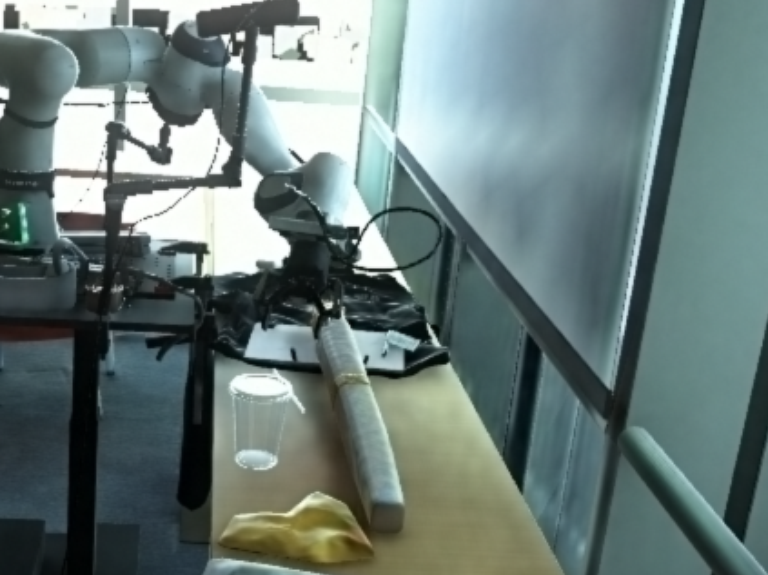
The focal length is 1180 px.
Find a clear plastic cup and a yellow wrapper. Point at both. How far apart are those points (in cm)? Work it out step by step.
Clear plastic cup: at (258, 447), depth ≈ 174.5 cm
Yellow wrapper: at (320, 517), depth ≈ 160.4 cm
Gap across the image ≈ 11.9 cm
Depth gap = 174.5 - 160.4 = 14.1 cm
Total distance = √(gap across the image² + depth gap²) = √(11.9² + 14.1²) = 18.5 cm
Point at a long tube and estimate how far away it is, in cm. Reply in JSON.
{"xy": [334, 367], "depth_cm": 204.0}
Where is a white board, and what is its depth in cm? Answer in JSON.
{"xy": [300, 340], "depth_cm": 228.4}
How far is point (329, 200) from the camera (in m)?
2.037
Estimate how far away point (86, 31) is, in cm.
223.0
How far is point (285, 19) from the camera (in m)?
1.975
